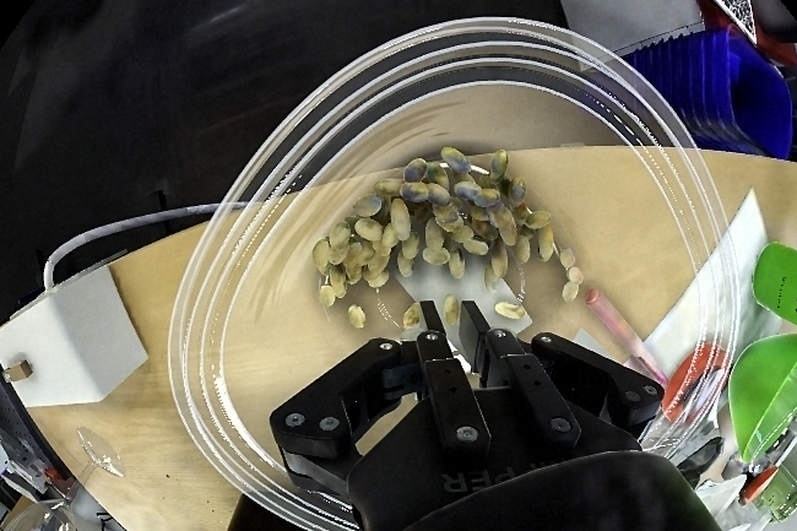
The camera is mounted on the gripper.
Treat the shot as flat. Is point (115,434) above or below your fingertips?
Point (115,434) appears below the fingertips in the shot.

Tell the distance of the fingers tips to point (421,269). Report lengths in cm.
approx 2.9 centimetres

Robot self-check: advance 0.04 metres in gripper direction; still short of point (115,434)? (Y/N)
N

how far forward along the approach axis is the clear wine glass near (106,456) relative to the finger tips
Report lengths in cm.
1.1 centimetres forward.

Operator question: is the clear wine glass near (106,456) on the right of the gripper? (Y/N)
N

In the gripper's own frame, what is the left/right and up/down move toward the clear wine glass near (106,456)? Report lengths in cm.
The gripper should go 35.7 centimetres left and 17.1 centimetres down.

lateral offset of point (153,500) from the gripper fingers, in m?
Maybe 0.335 metres left.

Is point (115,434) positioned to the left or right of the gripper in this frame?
Left for point (115,434).

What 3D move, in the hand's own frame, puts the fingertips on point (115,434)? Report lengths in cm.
The fingertips will meet point (115,434) after a gripper-frame move of 32.0 centimetres left, 13.7 centimetres down and 1.9 centimetres forward.

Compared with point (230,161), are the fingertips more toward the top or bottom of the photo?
The fingertips are closer to the bottom edge than point (230,161).

